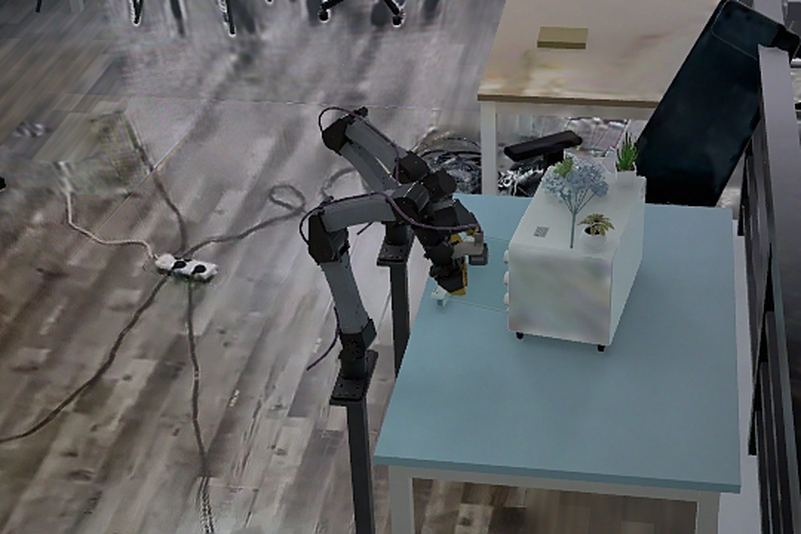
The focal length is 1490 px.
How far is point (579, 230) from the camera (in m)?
3.609
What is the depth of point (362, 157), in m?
4.017
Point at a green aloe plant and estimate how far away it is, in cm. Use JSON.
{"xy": [626, 168], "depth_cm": 377.8}
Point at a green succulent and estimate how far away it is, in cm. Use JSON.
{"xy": [597, 232], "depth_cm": 352.3}
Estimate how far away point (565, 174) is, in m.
3.707
